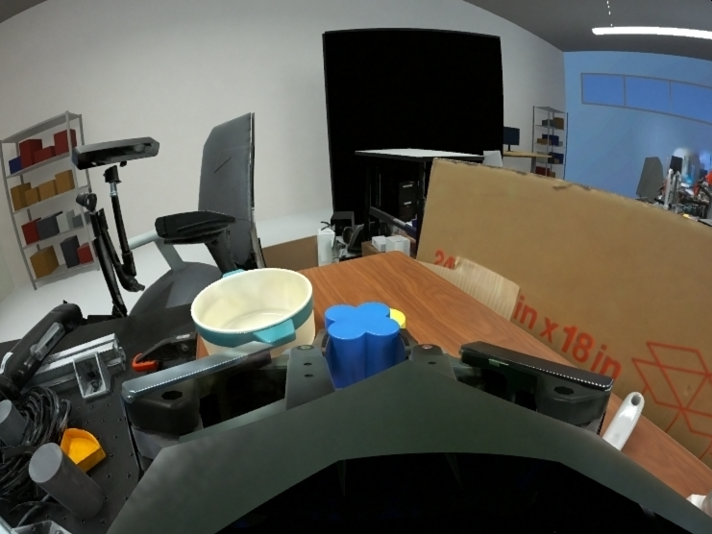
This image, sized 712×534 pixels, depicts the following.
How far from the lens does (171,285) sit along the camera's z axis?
1023 millimetres

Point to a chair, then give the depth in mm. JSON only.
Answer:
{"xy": [221, 159], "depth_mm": 942}

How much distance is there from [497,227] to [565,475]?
0.386 metres

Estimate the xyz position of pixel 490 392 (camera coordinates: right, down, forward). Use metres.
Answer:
(0.050, 0.046, 0.099)

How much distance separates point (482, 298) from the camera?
0.403 metres

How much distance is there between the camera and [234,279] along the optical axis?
0.337 meters

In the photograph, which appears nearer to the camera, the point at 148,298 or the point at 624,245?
the point at 624,245

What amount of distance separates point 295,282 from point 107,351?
26.4 cm

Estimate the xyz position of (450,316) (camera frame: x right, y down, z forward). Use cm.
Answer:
(11.0, 5.8, 34.5)

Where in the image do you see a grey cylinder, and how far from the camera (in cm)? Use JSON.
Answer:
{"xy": [82, 482], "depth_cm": 13.2}

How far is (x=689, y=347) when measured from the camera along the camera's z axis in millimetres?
146

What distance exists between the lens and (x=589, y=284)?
0.834 ft

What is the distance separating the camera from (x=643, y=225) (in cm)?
19.4

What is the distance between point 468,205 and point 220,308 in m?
0.359

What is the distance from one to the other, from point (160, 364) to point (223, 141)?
817mm

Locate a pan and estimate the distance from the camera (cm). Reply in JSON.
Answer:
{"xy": [620, 428], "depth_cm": 13.2}

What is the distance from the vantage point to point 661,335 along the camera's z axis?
176mm

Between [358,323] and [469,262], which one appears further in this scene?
[469,262]

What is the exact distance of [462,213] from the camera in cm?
43.2

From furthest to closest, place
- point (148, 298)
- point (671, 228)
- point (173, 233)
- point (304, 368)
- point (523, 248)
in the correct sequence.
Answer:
1. point (148, 298)
2. point (173, 233)
3. point (523, 248)
4. point (671, 228)
5. point (304, 368)
